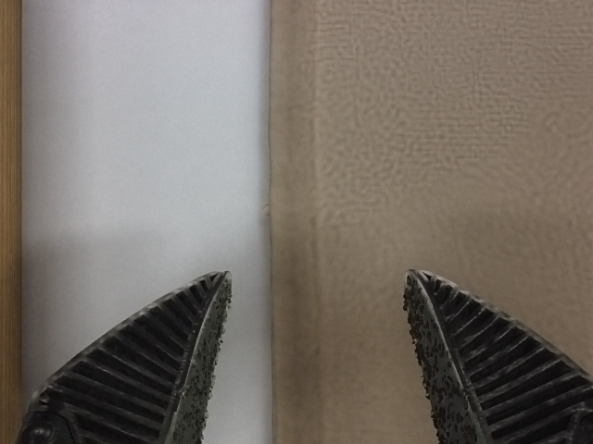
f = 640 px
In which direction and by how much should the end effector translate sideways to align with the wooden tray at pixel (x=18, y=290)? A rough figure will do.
left 3 inches

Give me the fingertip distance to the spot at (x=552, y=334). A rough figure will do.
3 inches

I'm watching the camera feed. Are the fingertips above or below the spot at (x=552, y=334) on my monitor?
above

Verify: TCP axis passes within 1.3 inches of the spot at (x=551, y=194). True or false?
false

